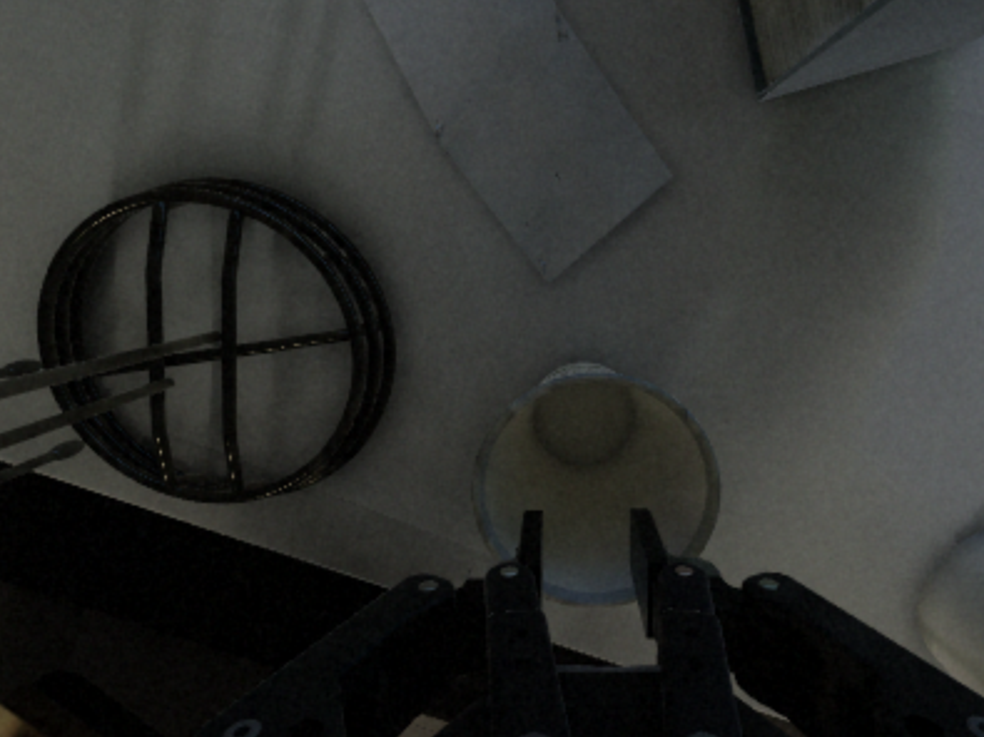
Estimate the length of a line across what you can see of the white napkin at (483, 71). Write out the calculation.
True size ≈ 7.9 cm
Edges: (421, 109), (566, 22)
Size in pixels = √((566 - 421)² + (109 - 22)²) = 169 px
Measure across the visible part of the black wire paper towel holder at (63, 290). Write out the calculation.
True size ≈ 14.6 cm
Edges: (150, 189), (162, 492)
Size in pixels = √((162 - 150)² + (492 - 189)²) = 303 px
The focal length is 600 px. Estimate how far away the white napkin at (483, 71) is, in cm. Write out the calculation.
Distance from the camera = focal length × true size / size in pixels = 600 × 7.9 / 169 = 28.0 cm
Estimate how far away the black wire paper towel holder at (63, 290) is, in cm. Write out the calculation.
Distance from the camera = focal length × true size / size in pixels = 600 × 14.6 / 303 = 28.9 cm
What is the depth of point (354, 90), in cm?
28.8
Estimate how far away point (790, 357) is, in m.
0.316
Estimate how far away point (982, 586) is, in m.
0.309
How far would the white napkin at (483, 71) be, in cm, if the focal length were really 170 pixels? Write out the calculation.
Distance from the camera = focal length × true size / size in pixels = 170 × 7.9 / 169 = 7.9 cm
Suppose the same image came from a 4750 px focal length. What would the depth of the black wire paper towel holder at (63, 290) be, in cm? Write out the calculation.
Distance from the camera = focal length × true size / size in pixels = 4750 × 14.6 / 303 = 228.9 cm
